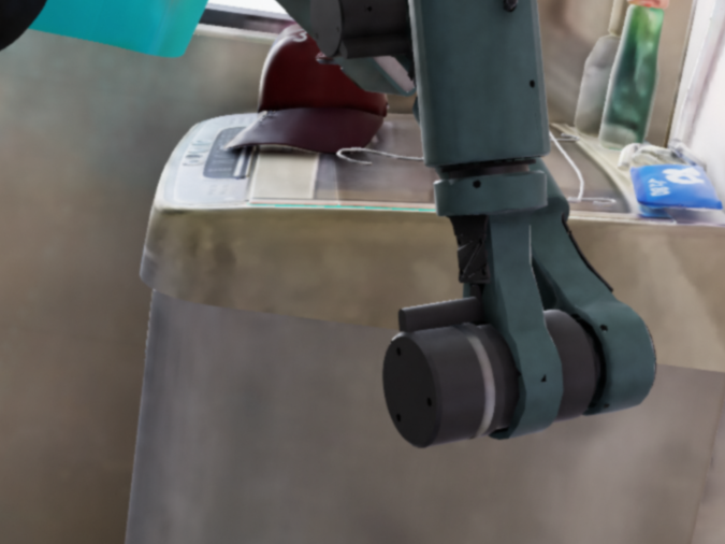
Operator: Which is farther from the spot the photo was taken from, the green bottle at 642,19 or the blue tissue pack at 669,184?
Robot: green bottle
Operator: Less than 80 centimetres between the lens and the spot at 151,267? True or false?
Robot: False.
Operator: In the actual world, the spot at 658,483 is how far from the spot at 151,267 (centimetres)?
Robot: 46
